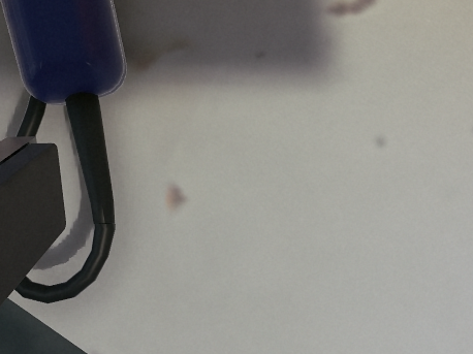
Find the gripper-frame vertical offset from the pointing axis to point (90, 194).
2.5 centimeters down

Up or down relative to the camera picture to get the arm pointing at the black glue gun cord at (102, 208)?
Down

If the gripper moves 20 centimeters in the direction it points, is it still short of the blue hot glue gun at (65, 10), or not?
No

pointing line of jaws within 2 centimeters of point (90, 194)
No

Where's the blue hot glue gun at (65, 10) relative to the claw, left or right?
Left

